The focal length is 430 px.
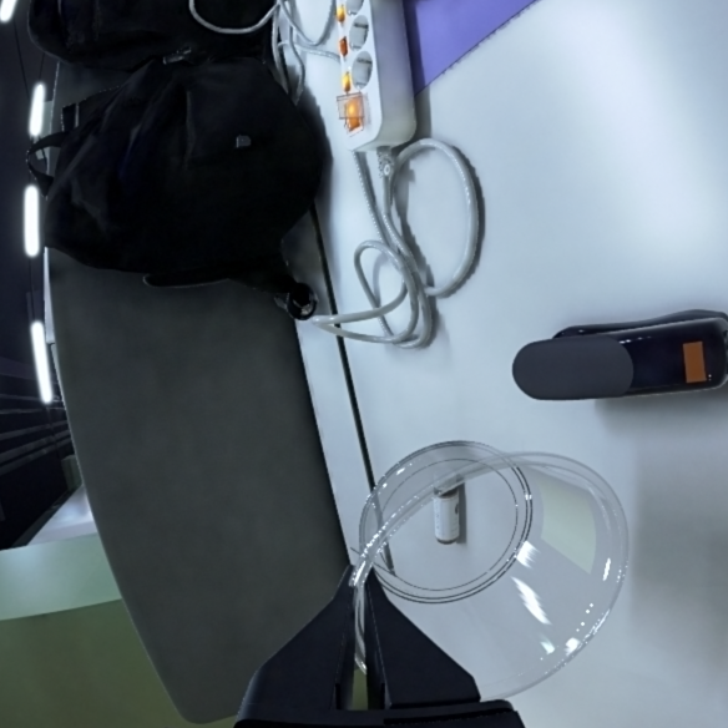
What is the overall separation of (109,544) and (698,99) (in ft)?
2.682

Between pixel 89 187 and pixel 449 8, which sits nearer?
pixel 449 8

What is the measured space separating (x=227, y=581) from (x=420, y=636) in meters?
0.651

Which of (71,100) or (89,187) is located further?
(71,100)

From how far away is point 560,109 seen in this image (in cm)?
22.4

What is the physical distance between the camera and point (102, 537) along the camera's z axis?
1.810ft

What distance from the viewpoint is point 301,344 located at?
0.717 metres

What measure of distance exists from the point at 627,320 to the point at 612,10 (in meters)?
0.192

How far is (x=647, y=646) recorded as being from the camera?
0.223 metres

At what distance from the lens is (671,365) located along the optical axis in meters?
0.158

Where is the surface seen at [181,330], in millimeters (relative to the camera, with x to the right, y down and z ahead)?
(-290, -51, 645)

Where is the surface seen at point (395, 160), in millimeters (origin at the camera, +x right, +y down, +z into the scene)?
(31, -193, 379)

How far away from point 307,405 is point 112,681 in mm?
1450

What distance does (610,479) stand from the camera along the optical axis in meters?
0.252

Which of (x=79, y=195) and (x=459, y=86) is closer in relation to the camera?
(x=459, y=86)

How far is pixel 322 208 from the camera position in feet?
1.808

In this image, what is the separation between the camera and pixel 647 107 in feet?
0.571
